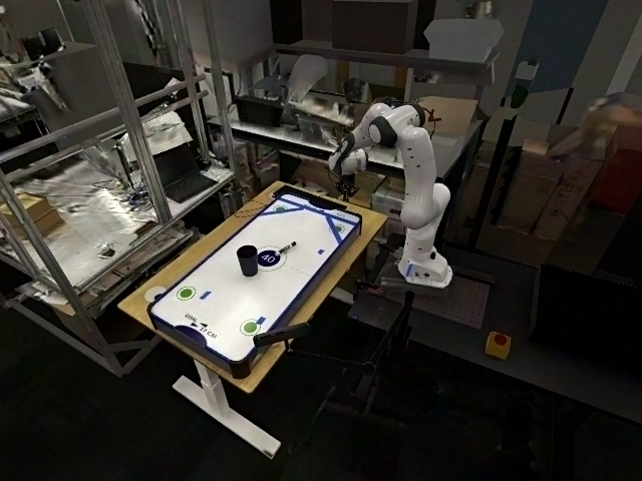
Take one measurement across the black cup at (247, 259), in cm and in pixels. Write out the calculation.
True size ≈ 13.3 cm
Endpoints: (247, 245), (247, 276)
Size in the image = 276 − 245 = 31 px
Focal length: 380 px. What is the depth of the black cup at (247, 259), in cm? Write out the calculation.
Depth = focal length × true size / size in the image = 380 × 13.3 / 31 = 163.0 cm
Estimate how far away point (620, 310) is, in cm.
141.4
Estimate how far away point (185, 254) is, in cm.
193.2
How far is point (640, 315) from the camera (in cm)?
139.2
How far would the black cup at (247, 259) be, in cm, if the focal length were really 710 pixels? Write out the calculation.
Depth = focal length × true size / size in the image = 710 × 13.3 / 31 = 304.6 cm
